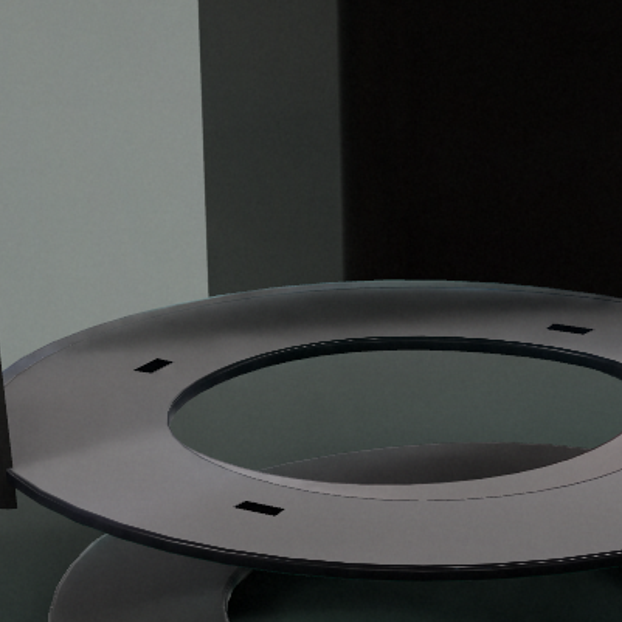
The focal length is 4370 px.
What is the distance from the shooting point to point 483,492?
0.47 meters

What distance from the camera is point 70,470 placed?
47.1cm

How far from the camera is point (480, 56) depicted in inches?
43.82

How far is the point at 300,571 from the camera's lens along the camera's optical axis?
44.4cm

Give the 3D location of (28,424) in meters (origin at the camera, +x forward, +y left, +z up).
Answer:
(0.486, 0.031, -0.013)

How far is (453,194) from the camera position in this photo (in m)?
1.12

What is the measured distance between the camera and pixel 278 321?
1.713 ft

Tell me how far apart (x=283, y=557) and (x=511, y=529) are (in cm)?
2.5

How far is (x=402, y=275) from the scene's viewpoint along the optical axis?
112.8cm

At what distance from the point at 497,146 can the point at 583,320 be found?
60.2 cm

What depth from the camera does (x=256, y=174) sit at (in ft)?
4.00

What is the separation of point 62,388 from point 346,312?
0.142 feet

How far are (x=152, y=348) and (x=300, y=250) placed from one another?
66.8cm

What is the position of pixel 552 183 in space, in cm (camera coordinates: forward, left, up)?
(113.0, -6.3, 3.3)

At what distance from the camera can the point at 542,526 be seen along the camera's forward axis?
0.45 meters

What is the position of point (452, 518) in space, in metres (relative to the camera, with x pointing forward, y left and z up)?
(0.456, -0.015, -0.022)
